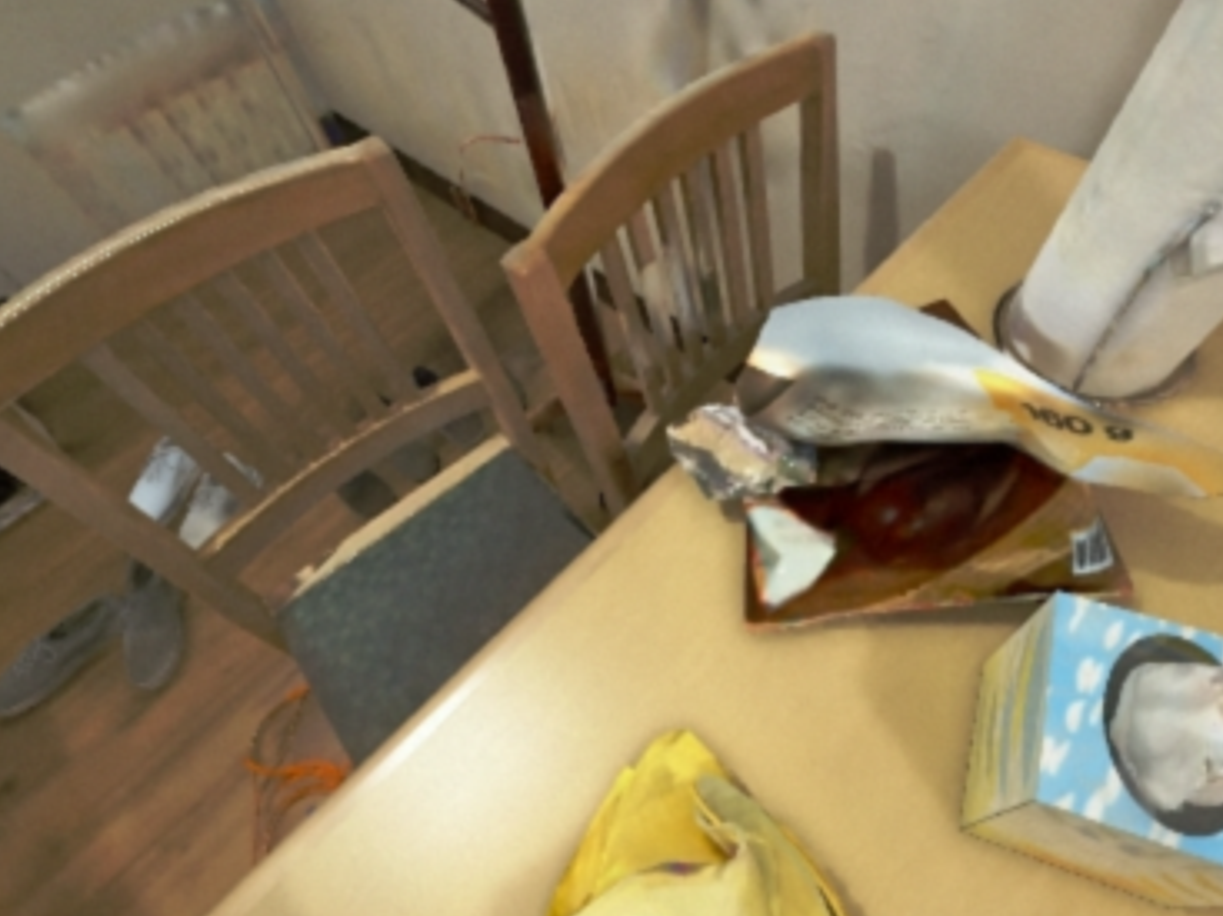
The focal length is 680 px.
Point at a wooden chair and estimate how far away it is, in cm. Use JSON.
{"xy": [381, 614], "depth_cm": 84.1}
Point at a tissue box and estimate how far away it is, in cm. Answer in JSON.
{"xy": [1194, 747], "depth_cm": 28.7}
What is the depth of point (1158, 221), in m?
0.44
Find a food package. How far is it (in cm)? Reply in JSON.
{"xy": [871, 384], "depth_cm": 45.0}
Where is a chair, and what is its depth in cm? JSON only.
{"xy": [778, 81], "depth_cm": 73.4}
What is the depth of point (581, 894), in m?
0.41
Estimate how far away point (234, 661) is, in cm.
134.3
